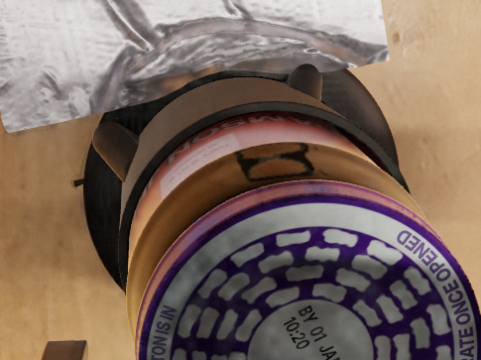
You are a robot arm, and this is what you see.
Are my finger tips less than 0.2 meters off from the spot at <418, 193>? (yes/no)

yes

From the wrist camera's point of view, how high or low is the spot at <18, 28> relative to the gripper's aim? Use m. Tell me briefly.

About 0.054 meters up.

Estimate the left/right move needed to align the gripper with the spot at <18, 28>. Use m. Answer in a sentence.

That's 0.073 meters to the left.

